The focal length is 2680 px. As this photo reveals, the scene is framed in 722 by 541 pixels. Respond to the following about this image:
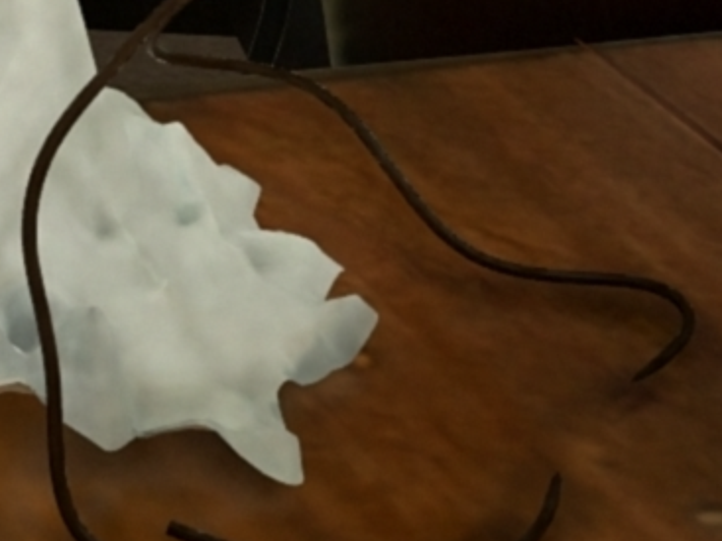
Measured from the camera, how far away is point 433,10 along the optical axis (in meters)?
0.833

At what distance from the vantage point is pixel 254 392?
0.466 meters

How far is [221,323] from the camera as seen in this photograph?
18.44 inches

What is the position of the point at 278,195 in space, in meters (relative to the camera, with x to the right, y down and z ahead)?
(-0.017, -0.015, 0.539)

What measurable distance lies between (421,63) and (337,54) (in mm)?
227

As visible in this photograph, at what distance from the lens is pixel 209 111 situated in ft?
1.858

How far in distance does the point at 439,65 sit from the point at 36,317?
20.3 centimetres

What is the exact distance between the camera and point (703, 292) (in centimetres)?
53.7

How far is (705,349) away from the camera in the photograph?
0.518 meters

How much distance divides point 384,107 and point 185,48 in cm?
179.9

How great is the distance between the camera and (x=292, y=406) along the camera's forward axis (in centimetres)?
47.3

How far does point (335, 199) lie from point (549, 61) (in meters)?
0.098

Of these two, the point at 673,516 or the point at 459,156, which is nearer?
the point at 673,516

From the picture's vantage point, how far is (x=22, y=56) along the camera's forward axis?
46.4 centimetres

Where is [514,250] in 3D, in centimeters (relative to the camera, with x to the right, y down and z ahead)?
(3.1, -0.4, 53.8)

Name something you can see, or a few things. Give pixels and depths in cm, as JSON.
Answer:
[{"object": "dark string", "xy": [58, 471], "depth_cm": 42.3}]

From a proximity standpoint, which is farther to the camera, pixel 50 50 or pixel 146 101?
pixel 146 101
